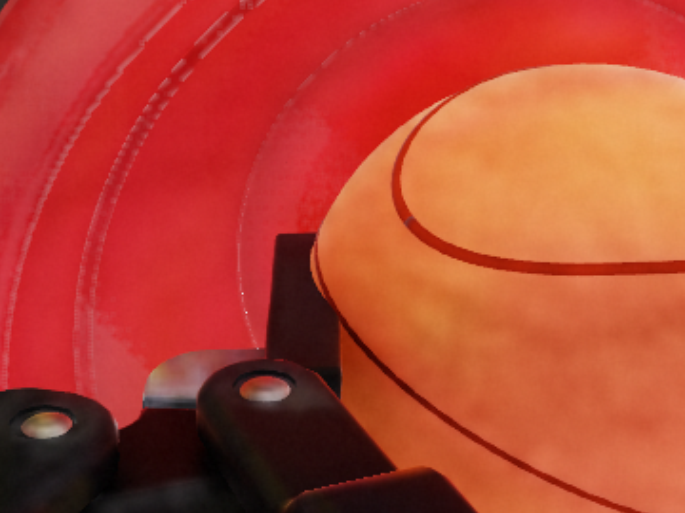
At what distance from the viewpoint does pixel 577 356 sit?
13.0cm

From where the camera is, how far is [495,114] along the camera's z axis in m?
0.145

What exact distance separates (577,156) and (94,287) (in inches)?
3.23

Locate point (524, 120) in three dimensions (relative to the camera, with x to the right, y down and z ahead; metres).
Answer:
(0.018, -0.014, 0.142)

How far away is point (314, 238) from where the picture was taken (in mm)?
163

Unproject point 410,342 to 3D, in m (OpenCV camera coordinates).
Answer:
(0.006, 0.008, 0.137)

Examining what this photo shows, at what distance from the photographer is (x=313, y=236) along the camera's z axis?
164mm

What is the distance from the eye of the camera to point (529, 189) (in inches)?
5.35

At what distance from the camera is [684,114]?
0.143 meters

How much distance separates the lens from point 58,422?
11.9 centimetres

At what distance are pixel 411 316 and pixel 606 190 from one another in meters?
0.022

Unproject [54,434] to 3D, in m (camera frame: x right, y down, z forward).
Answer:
(-0.024, 0.015, 0.118)

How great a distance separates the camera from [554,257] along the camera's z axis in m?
0.132

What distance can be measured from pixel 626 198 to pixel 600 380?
0.018 m

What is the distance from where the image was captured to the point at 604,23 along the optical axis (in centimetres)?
21.4
